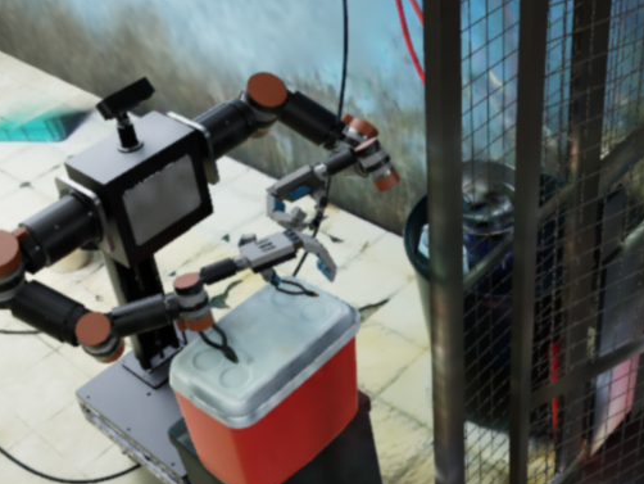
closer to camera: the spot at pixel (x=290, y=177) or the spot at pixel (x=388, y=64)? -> The spot at pixel (x=290, y=177)
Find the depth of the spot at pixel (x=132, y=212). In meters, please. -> Around 2.53 m
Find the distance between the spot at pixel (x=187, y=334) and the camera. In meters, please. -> Around 3.38 m
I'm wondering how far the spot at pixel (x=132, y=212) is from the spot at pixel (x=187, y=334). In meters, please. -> Around 0.94 m
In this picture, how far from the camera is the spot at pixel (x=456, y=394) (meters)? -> Around 2.26 m
